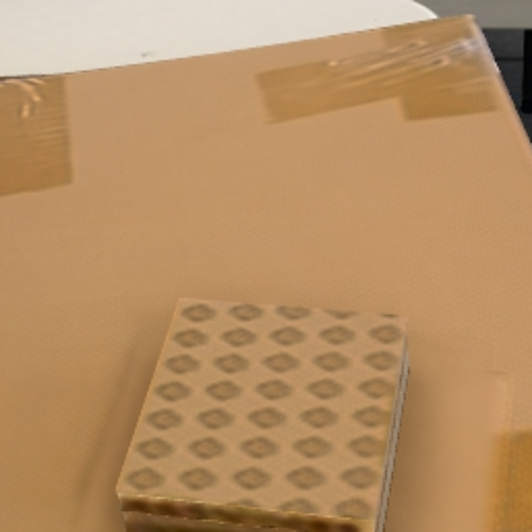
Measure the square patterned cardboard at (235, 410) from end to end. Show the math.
Actual span ≈ 10.0 cm
Endpoints: (145, 400), (393, 428)
Span in the image = √((393 - 145)² + (428 - 400)²) = 250 px
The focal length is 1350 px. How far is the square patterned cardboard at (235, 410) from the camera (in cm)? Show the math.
Depth = focal length × actual span / span in the image = 1350 × 10.0 / 250 = 54.0 cm
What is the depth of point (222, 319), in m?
0.574
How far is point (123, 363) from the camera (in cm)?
60.7
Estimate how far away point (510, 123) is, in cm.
70.7
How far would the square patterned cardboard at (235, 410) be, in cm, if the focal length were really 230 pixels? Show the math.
Depth = focal length × actual span / span in the image = 230 × 10.0 / 250 = 9.2 cm
